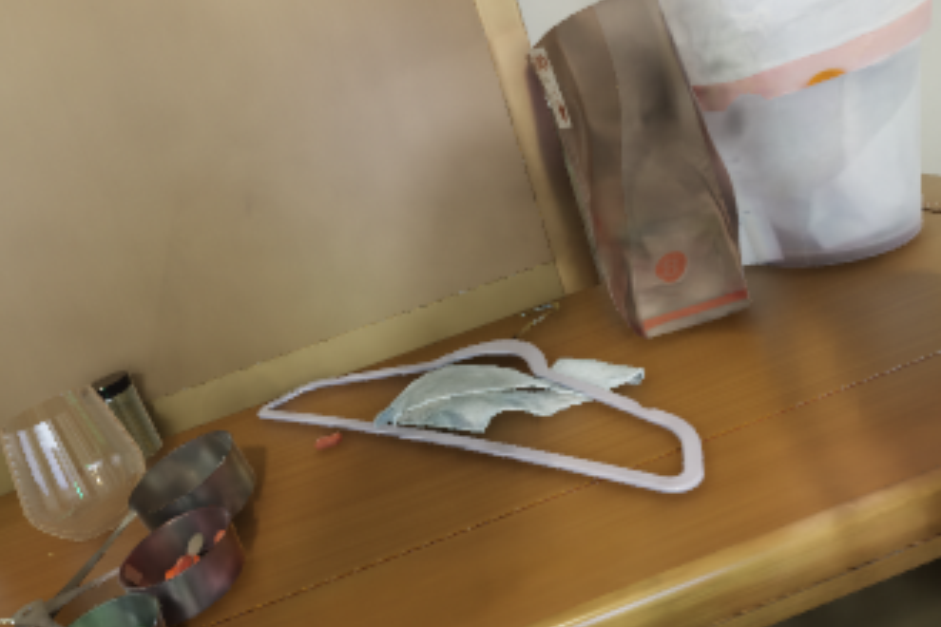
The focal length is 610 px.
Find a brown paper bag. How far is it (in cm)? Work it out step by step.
Location: (600, 69)
Opposite edges: (588, 5), (701, 323)
Size in pixels = sqrt((701 - 588)^2 + (323 - 5)^2) = 337 px
True size: about 27.9 cm
Distance from the camera = focal length * true size / size in pixels = 610 * 27.9 / 337 = 50.5 cm
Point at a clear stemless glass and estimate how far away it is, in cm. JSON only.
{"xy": [58, 497], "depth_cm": 46.8}
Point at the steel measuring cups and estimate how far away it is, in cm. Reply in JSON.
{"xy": [175, 505], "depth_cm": 43.0}
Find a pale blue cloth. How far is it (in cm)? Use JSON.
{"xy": [443, 406], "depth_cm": 50.5}
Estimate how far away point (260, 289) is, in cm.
63.9
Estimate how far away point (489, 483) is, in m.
0.409
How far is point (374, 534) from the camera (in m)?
0.396
